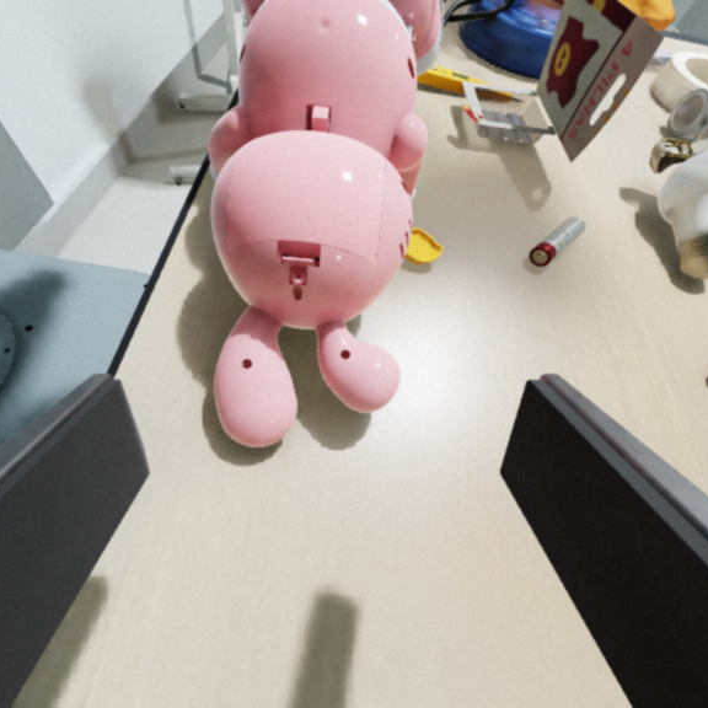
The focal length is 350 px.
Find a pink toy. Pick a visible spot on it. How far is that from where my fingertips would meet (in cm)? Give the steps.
Where the fingertips would meet: pixel (325, 429), depth ≈ 8.4 cm
Pink toy: pixel (358, 92), depth ≈ 14.5 cm
Ahead = object depth − fingertip depth = 14.5 − 8.4 = 6.1 cm
Right of the fingertips ≈ 1.3 cm
Down from the fingertips ≈ -12.5 cm
Straight-line distance = √(ahead² + right² + down²) = √(6.1² + 1.3² + (-12.5)²) = 14.0 cm
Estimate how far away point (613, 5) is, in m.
0.23
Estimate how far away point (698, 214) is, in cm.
24.0
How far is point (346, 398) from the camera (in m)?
0.15
